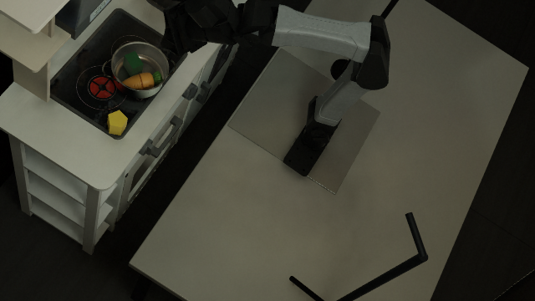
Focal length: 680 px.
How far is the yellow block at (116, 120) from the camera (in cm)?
144.2
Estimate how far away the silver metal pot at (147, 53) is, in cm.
143.0
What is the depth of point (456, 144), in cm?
181.2
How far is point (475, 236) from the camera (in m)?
2.220
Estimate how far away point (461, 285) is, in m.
2.135
